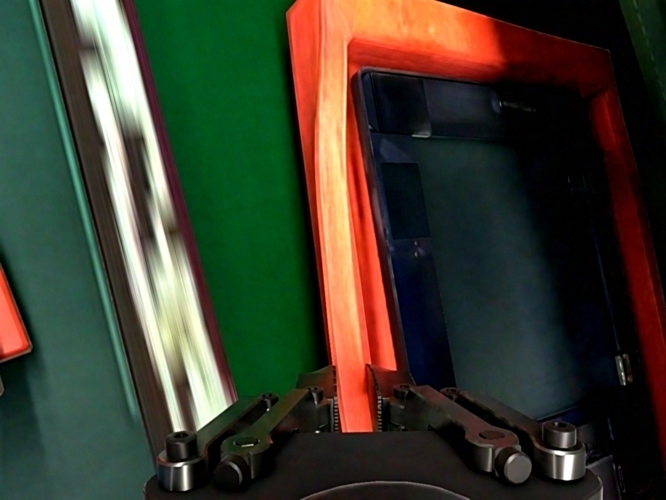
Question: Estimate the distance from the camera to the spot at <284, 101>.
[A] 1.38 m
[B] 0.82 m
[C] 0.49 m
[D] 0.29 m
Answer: [D]

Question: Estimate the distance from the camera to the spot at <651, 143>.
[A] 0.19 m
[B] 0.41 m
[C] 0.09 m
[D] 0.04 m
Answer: [B]

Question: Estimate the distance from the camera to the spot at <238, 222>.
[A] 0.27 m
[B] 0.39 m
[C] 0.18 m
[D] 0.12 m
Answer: [A]

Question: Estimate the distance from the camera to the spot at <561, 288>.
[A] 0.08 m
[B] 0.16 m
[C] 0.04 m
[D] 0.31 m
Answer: [D]

